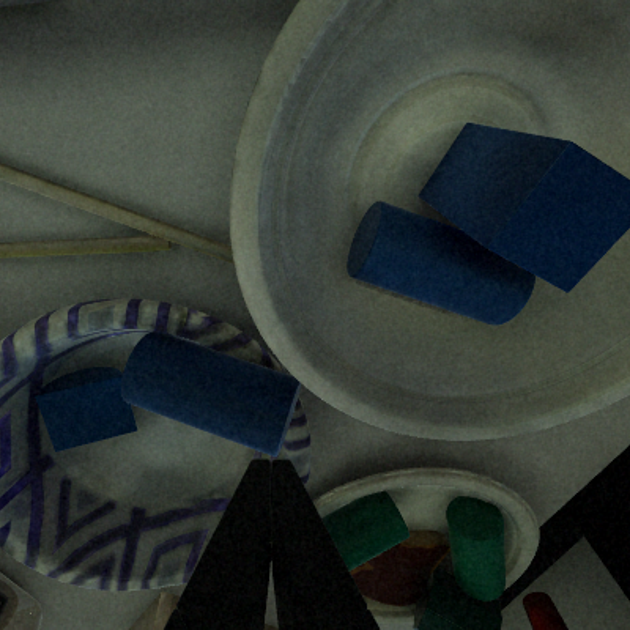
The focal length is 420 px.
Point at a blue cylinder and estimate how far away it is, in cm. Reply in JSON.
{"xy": [479, 290], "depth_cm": 14.5}
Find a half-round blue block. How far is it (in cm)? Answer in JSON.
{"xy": [85, 413], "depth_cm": 18.6}
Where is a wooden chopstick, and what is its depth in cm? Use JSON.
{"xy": [90, 202], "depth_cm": 16.3}
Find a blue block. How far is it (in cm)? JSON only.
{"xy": [473, 185], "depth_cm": 12.7}
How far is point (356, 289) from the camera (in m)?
0.175
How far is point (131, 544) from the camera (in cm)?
21.0
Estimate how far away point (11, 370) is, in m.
0.160
